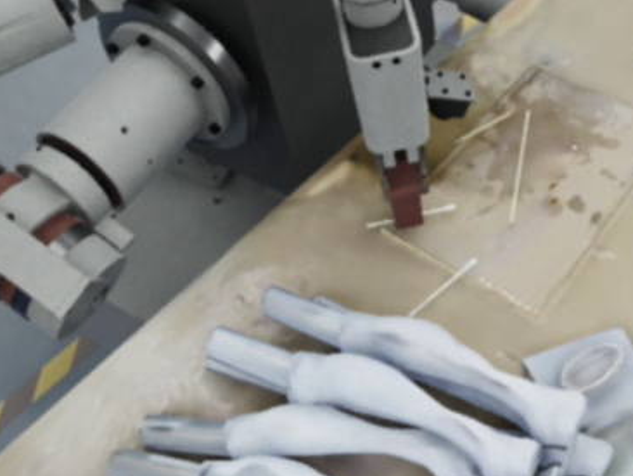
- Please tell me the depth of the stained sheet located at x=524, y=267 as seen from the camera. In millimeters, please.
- 676 millimeters
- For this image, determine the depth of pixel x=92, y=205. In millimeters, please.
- 784 millimeters
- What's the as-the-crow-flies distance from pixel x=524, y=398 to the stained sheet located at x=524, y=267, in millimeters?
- 139 millimeters
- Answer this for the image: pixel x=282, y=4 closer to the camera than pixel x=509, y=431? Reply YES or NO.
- NO
